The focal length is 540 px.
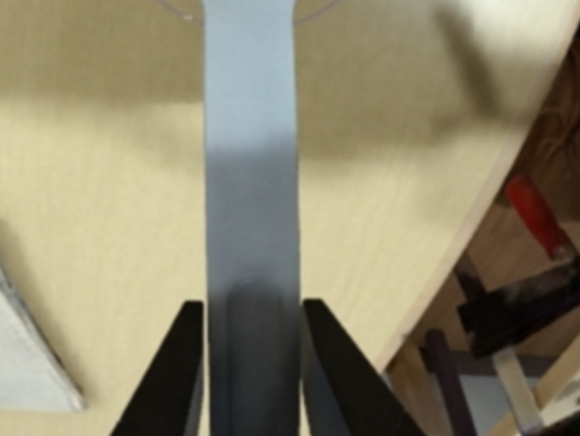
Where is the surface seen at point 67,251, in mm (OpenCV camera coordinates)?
(-135, 23, 308)

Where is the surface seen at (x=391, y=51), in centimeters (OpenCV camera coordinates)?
(5.1, -7.9, 24.7)

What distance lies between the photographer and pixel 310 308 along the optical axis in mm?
109

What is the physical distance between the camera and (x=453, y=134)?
0.279m

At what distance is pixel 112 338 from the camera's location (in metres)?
0.361

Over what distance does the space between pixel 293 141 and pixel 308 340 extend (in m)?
0.040

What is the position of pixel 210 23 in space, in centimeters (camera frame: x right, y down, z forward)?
(-1.7, -4.1, 10.7)

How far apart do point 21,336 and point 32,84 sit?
0.184 metres

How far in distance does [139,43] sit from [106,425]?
35.2 centimetres

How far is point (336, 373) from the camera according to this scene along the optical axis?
93 millimetres

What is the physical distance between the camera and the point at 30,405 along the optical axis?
15.51 inches

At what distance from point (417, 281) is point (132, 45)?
0.752ft

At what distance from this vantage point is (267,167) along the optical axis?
0.109 m

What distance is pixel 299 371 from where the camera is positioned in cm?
10.9

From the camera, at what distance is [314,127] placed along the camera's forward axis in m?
0.269

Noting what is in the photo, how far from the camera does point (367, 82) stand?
0.256 m
